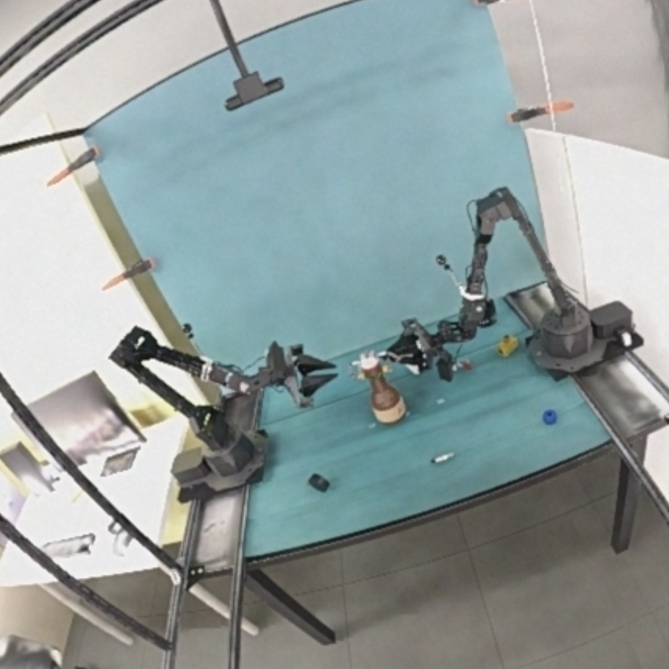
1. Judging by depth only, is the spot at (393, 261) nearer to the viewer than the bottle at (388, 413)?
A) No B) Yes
A) No
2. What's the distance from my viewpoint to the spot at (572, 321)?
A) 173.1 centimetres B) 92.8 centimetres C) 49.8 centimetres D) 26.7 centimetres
B) 92.8 centimetres
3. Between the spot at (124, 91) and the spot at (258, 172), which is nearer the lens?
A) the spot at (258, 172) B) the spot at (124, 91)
A) the spot at (258, 172)
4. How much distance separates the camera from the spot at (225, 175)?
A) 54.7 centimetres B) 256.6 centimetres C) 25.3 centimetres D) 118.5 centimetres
D) 118.5 centimetres
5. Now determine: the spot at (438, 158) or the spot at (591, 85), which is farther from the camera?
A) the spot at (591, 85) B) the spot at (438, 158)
A) the spot at (591, 85)
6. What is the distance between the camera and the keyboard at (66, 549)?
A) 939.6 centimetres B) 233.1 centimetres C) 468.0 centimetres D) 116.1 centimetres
D) 116.1 centimetres
